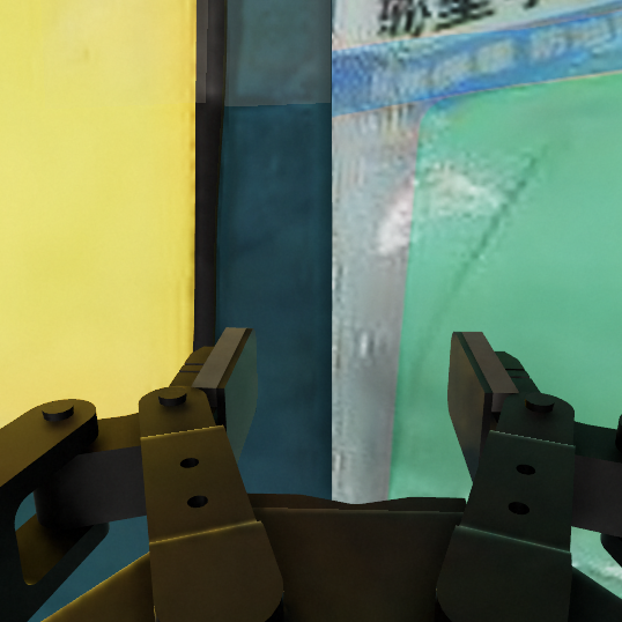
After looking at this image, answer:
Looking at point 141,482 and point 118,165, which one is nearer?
point 141,482

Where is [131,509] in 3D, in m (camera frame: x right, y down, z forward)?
(-0.032, 0.035, 0.113)

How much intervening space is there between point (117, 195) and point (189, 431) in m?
0.136

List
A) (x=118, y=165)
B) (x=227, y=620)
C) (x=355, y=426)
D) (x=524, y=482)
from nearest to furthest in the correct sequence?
(x=227, y=620)
(x=524, y=482)
(x=118, y=165)
(x=355, y=426)

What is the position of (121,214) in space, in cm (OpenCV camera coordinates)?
(-6.3, -3.2, 21.1)

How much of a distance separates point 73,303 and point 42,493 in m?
0.124

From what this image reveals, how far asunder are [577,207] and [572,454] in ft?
0.383

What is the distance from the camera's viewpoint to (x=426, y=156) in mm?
189

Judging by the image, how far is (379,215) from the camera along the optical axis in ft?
0.655

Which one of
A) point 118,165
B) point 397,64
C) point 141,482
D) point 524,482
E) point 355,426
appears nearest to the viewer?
point 524,482

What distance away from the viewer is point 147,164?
20.6 centimetres

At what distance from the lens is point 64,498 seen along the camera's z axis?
109mm

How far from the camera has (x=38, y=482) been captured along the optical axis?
9.7 centimetres

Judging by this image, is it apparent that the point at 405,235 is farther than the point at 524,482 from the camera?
Yes

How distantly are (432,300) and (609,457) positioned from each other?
0.342 feet

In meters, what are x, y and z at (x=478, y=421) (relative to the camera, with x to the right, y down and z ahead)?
(0.033, 0.022, 0.124)

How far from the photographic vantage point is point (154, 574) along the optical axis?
63mm

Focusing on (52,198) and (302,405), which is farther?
(302,405)

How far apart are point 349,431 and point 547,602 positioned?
174mm

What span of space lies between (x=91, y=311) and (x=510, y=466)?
17.4 cm

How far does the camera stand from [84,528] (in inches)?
4.39

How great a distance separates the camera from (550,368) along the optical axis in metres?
0.205

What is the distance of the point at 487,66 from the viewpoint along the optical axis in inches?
6.99
